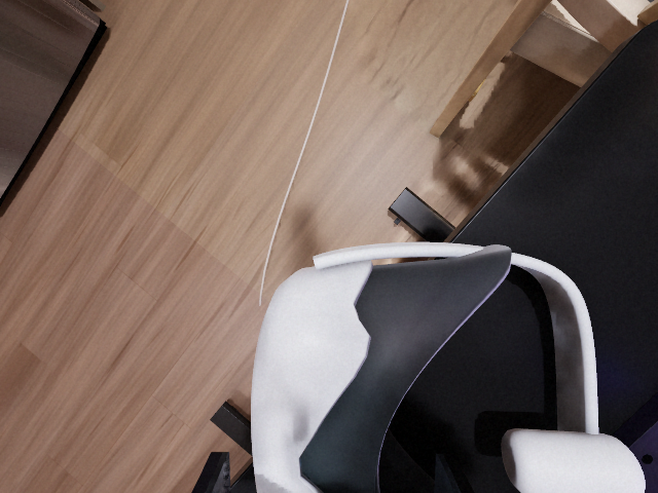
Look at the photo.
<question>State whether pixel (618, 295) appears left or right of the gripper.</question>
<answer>right</answer>
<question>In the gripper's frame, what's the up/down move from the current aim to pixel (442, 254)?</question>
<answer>88 millimeters up</answer>
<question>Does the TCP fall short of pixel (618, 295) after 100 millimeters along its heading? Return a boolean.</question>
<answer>false</answer>
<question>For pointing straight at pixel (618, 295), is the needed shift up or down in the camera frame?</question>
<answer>up</answer>
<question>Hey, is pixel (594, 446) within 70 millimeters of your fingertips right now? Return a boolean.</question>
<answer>false</answer>
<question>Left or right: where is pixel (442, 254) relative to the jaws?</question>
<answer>right</answer>
